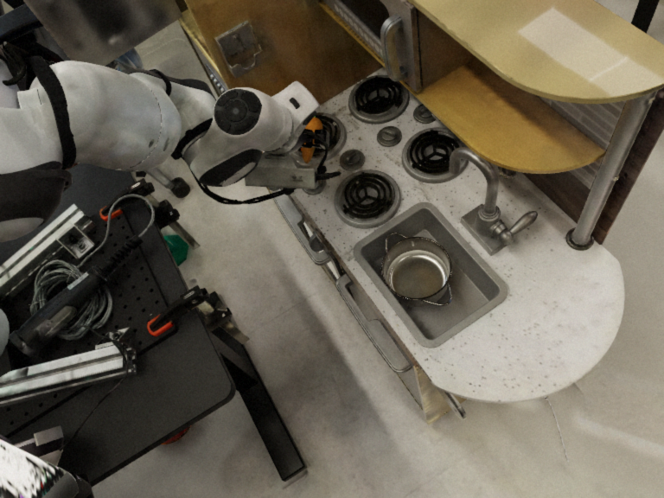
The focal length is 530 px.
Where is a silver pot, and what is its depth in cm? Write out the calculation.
Position in the image: (414, 264)
Edges: (381, 269), (451, 269)
Apparent size = 451 - 381 = 70 px
Real size ~ 13.0 cm
Distance from the camera = focal length * real size / apparent size = 530 * 13.0 / 70 = 98.4 cm
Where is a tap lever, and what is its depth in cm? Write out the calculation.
Position in the image: (505, 236)
Edges: (498, 239), (531, 211)
Apparent size = sqrt((531 - 498)**2 + (239 - 211)**2) = 43 px
Real size ~ 7.4 cm
Distance from the camera = focal length * real size / apparent size = 530 * 7.4 / 43 = 91.2 cm
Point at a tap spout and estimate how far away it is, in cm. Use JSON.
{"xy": [456, 157], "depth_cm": 87.6}
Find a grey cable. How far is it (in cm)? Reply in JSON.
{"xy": [40, 284], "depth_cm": 91.2}
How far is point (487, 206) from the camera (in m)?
0.91
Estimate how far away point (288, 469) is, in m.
1.37
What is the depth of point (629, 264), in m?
1.49
